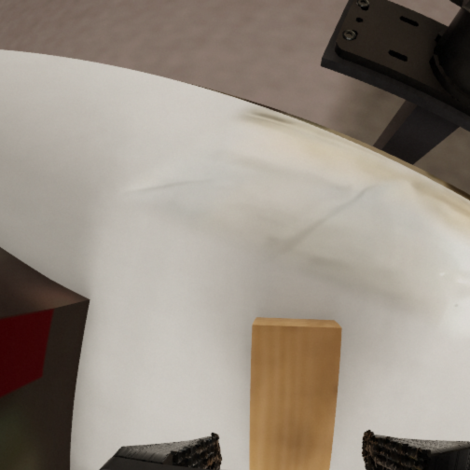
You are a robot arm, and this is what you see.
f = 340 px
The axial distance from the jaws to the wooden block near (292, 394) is 26 millimetres.
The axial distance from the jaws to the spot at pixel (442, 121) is 85 millimetres.
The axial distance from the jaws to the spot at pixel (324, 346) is 25 millimetres.
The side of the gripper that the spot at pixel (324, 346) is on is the right.
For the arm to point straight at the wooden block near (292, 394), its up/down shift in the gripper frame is 22 millimetres up.
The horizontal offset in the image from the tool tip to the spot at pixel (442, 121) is 134 millimetres right.
